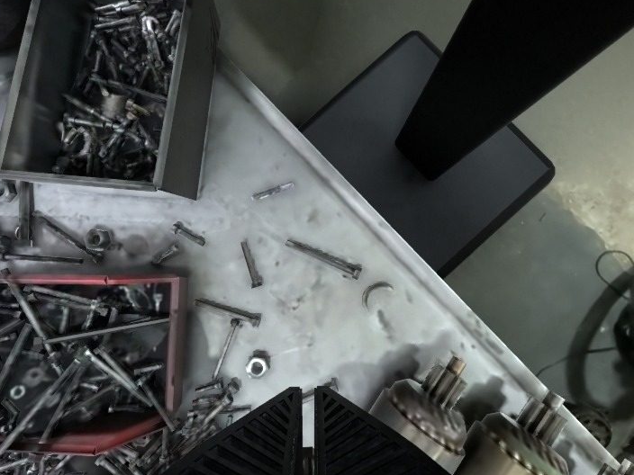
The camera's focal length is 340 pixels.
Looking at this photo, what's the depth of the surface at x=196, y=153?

around 257 mm

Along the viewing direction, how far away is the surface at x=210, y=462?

around 63 mm

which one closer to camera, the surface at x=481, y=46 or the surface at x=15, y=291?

the surface at x=15, y=291

